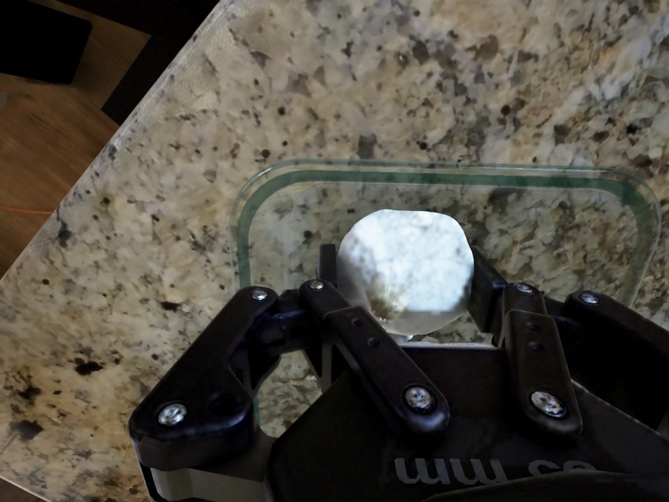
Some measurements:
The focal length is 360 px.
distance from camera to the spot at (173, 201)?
192 mm
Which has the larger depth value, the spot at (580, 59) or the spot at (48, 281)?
the spot at (48, 281)
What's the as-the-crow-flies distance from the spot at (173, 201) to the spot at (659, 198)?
262 mm
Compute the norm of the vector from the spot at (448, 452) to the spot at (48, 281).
236 mm
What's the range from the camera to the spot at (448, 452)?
67 mm
